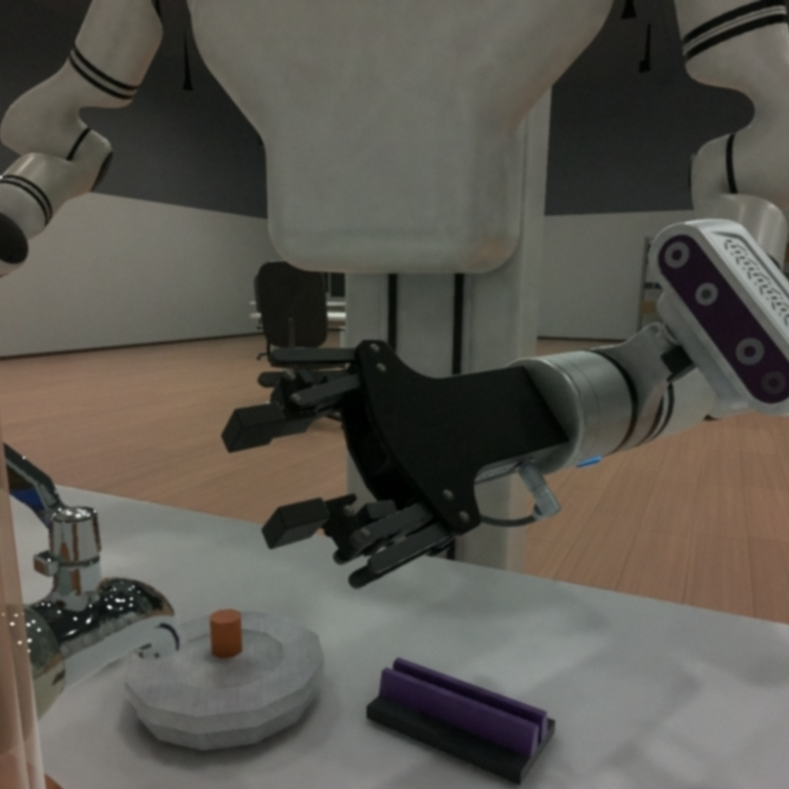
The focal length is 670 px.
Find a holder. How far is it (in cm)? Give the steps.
Location: (488, 731)
Edge pixels: (380, 681), (542, 752)
Size in the image = √((542 - 380)² + (752 - 681)²) = 177 px
Real size ≈ 8.6 cm
Distance from the camera = focal length · real size / size in the image = 670 · 8.6 / 177 = 32.6 cm
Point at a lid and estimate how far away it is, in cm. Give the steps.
Location: (210, 679)
Edge pixels: (124, 682), (323, 657)
Size in the image = √((323 - 124)² + (682 - 657)²) = 201 px
Real size ≈ 10.0 cm
Distance from the camera = focal length · real size / size in the image = 670 · 10.0 / 201 = 33.3 cm
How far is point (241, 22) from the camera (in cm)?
54.9
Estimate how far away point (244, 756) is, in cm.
31.6
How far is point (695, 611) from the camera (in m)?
0.462
